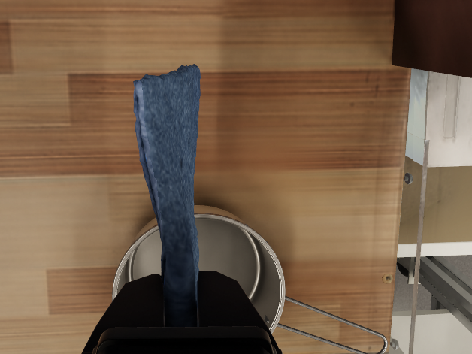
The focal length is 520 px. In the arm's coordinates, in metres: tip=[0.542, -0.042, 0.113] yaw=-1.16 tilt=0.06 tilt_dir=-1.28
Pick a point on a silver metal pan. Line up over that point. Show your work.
Silver metal pan: pixel (231, 240)
Where the gripper would land: (166, 163)
Error right in the image ≈ 0.040 m
Error up in the image ≈ -0.050 m
Image right, in the arm's axes = (cos(yaw), sin(yaw)) = (cos(-1.16), sin(-1.16)) = (0.399, -0.917)
Image up, in the arm's axes = (-sin(yaw), cos(yaw)) = (0.917, 0.399)
Move = error right × image right + error up × image up = 0.040 × (0.399, -0.917) + (-0.050) × (0.917, 0.399) = (-0.030, -0.057) m
New position = tip + move = (0.542, -0.042) + (-0.030, -0.057) = (0.512, -0.099) m
Distance to move = √((-0.030)² + (-0.057)²) = 0.064 m
Already lined up (within 0.02 m)? 0.064 ≥ 0.02, so no
